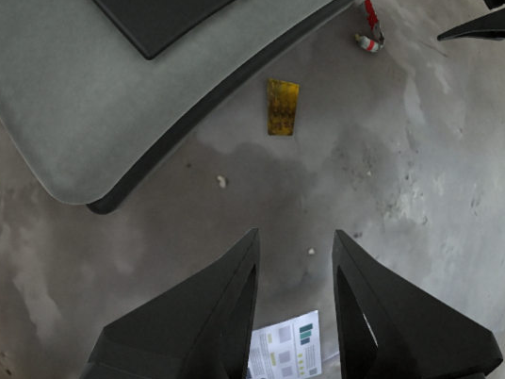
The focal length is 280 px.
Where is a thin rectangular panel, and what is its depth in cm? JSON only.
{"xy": [285, 100], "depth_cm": 40.8}
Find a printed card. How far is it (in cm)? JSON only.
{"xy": [294, 346], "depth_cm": 40.1}
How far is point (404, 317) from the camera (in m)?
0.047
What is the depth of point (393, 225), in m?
0.469
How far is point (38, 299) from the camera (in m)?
0.276
